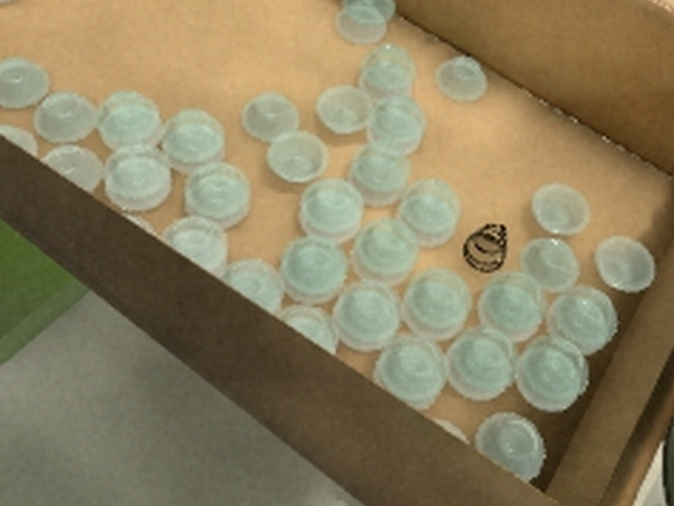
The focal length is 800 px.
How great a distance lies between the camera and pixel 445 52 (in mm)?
203

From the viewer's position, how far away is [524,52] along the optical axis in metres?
0.192

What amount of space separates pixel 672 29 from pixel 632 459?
0.321 feet

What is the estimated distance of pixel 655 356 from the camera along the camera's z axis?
0.427ft

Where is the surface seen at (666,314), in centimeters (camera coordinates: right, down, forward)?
(5.9, 1.1, 14.1)

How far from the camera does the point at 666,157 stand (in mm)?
189

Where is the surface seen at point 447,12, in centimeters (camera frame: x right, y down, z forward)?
(2.8, -6.1, 19.8)

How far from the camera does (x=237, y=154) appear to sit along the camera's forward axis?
181 mm

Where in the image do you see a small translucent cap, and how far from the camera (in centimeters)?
(419, 373), 14.9 centimeters

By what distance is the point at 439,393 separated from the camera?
0.523 ft

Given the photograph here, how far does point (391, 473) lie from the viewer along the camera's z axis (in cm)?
13.2

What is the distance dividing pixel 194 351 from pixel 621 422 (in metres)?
0.072

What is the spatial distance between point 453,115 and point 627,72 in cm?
4.2

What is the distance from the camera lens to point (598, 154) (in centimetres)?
19.2
